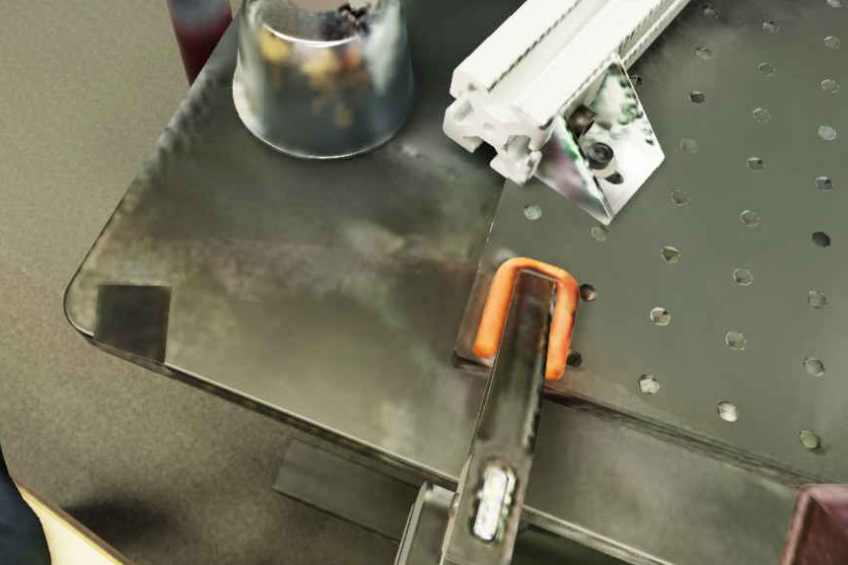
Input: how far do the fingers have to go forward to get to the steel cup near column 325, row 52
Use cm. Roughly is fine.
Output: around 19 cm
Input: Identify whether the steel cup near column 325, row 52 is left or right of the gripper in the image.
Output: left
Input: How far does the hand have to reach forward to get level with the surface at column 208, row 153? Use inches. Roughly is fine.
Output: around 9 in
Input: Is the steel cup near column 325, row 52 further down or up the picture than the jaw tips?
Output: up
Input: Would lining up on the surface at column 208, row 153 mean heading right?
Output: no
